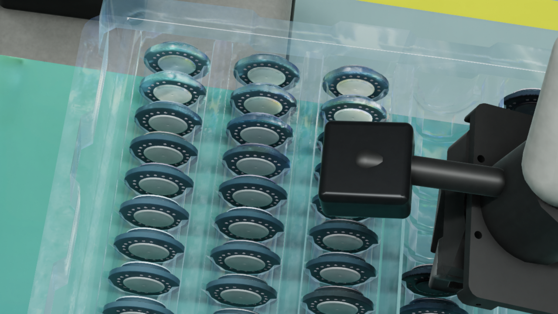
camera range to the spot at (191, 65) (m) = 0.77
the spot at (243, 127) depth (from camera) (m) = 0.75
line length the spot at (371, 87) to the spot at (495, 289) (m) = 0.20
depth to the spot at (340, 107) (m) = 0.75
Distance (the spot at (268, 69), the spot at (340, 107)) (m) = 0.05
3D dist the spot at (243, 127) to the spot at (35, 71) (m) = 0.14
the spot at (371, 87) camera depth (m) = 0.77
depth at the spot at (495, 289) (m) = 0.60
